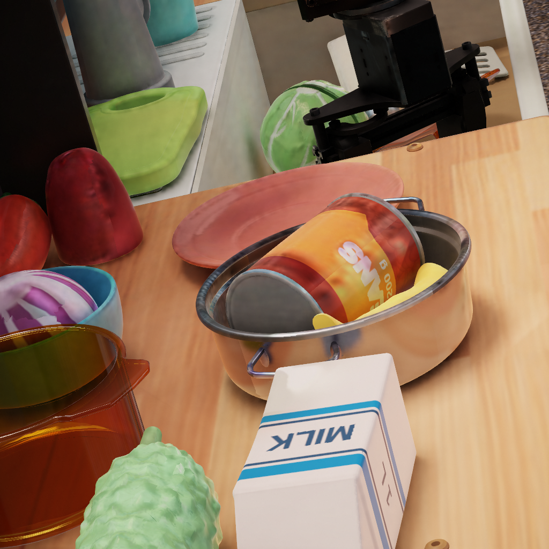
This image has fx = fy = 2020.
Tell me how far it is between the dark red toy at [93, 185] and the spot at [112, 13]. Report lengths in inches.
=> 8.0 inches
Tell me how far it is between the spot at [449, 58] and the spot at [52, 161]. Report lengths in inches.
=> 8.9 inches
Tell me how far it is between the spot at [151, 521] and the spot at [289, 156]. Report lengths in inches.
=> 21.4 inches
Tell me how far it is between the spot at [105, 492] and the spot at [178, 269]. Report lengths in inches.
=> 10.1 inches
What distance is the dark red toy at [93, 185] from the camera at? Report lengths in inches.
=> 33.2 inches
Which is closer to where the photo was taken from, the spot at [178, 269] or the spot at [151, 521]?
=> the spot at [151, 521]
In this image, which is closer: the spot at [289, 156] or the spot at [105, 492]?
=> the spot at [105, 492]
